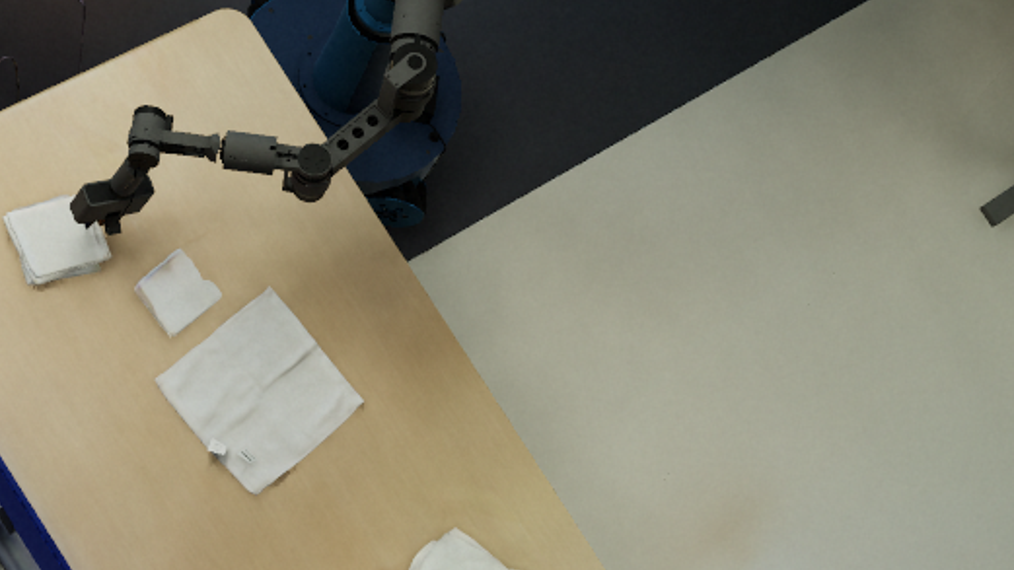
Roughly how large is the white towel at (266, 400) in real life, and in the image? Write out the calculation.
Real span ≈ 30.6 cm
Opposite edges: (212, 334), (309, 453)
Span in the image = √((309 − 212)² + (453 − 334)²) = 154 px
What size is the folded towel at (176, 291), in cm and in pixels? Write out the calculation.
Real span ≈ 13.1 cm
Opposite edges: (155, 266), (198, 317)
Span in the image = √((198 − 155)² + (317 − 266)²) = 67 px
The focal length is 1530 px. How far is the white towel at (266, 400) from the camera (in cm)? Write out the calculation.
Depth = focal length × real span / span in the image = 1530 × 30.6 / 154 = 304.0 cm
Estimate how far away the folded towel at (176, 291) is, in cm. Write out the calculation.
Depth = focal length × real span / span in the image = 1530 × 13.1 / 67 = 299.1 cm
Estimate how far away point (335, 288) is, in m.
3.145
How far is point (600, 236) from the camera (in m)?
4.156
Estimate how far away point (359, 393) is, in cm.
309.8
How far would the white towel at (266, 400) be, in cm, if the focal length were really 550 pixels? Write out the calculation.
Depth = focal length × real span / span in the image = 550 × 30.6 / 154 = 109.3 cm
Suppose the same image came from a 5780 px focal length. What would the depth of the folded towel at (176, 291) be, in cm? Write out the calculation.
Depth = focal length × real span / span in the image = 5780 × 13.1 / 67 = 1130.1 cm
